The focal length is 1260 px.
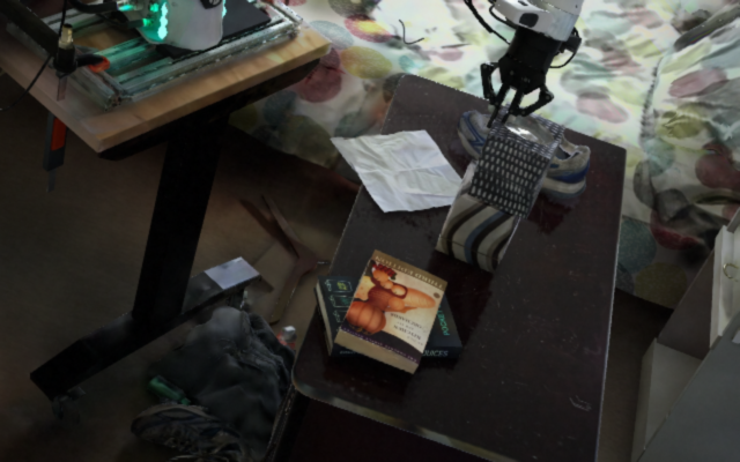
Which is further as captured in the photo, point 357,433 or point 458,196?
point 458,196

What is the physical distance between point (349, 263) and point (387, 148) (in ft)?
1.12

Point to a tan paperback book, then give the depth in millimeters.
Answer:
(375, 318), 1960 millimeters

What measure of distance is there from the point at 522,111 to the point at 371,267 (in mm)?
355

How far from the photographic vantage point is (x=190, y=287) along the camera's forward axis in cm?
290.4

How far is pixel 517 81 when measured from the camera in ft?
6.74

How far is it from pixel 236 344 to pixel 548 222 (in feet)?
2.71

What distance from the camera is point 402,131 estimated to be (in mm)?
2438

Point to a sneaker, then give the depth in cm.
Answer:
[206,431], 267.4 cm

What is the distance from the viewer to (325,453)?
6.623 ft

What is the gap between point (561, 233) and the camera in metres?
2.33

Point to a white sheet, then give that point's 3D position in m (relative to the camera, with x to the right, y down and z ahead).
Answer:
(397, 177), at (0.050, -0.099, 2.323)

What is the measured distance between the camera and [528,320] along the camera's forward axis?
6.999ft

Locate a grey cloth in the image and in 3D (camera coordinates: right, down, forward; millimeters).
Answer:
(220, 355), at (-332, 275, 2791)

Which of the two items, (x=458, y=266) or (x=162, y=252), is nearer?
(x=458, y=266)

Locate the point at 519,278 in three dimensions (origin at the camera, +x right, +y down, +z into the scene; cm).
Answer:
(26.2, 8.4, 220.6)

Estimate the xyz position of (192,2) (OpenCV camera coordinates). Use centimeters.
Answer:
(-32.1, -41.3, 227.8)

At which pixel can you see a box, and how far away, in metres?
(508, 174), 2.074 metres

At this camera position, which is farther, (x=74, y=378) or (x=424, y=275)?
(x=74, y=378)

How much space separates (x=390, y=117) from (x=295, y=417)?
28.41 inches

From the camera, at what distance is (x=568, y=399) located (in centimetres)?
202.1

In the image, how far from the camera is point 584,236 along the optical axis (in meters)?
2.35
